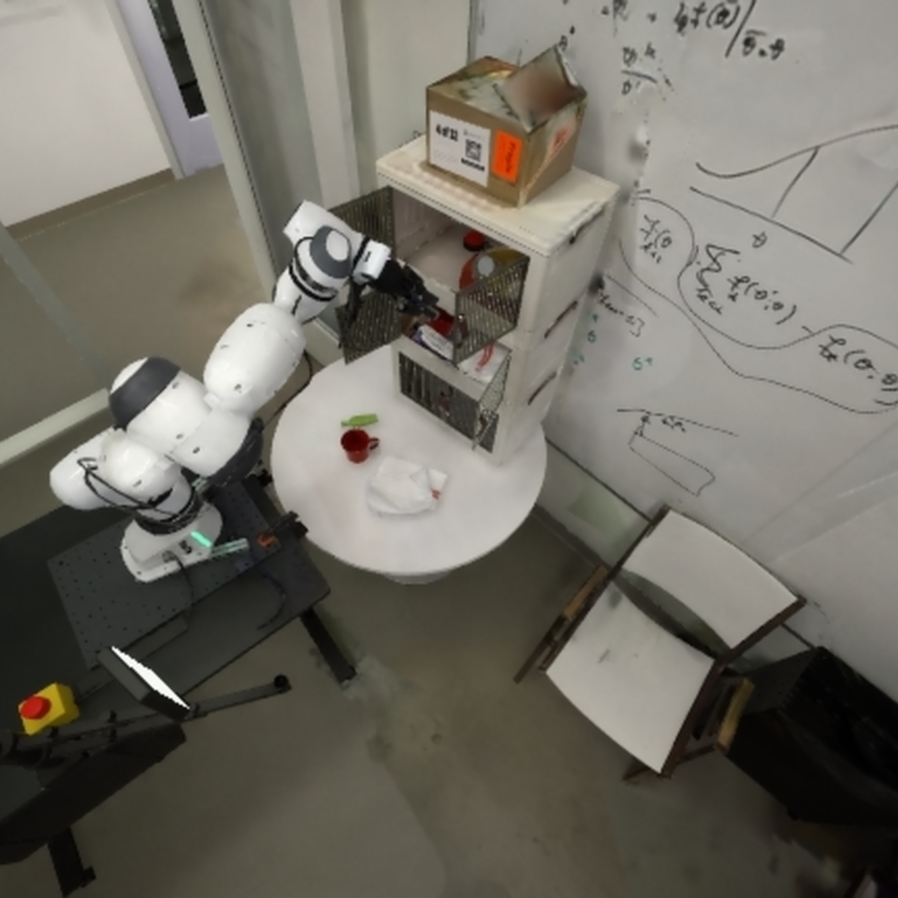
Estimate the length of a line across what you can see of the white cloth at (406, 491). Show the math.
True size ≈ 23.2 cm
Endpoints: (368, 478), (436, 501)
Size in pixels = √((436 - 368)² + (501 - 478)²) = 72 px
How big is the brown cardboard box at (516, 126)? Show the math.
True size ≈ 32.3 cm
Endpoints: (426, 126), (581, 126)
Size in pixels = 581 - 426 = 155 px
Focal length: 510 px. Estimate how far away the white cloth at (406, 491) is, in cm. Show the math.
Depth = focal length × true size / size in pixels = 510 × 23.2 / 72 = 164.3 cm
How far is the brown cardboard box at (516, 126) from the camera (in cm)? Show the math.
Depth = focal length × true size / size in pixels = 510 × 32.3 / 155 = 106.3 cm
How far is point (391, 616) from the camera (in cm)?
212.5
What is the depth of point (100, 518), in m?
1.294
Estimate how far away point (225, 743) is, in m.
1.849
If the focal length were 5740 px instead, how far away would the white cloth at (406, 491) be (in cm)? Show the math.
Depth = focal length × true size / size in pixels = 5740 × 23.2 / 72 = 1849.6 cm
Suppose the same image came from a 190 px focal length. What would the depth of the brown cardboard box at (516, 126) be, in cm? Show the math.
Depth = focal length × true size / size in pixels = 190 × 32.3 / 155 = 39.6 cm
